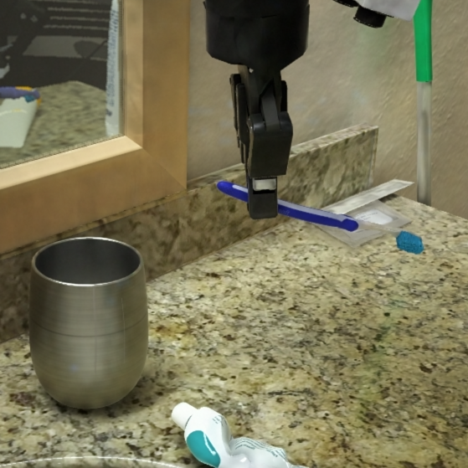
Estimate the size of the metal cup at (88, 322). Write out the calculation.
Real span ≈ 12.9 cm
Endpoints: (88, 236), (88, 408)
Span in the image = 408 - 236 = 172 px
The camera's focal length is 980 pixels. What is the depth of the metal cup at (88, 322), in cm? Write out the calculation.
Distance = focal length × real span / span in the image = 980 × 12.9 / 172 = 73.5 cm
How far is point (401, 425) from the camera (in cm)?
73.9
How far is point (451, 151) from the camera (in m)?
1.35
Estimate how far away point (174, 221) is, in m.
0.92
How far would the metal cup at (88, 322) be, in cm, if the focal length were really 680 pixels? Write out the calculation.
Distance = focal length × real span / span in the image = 680 × 12.9 / 172 = 51.0 cm
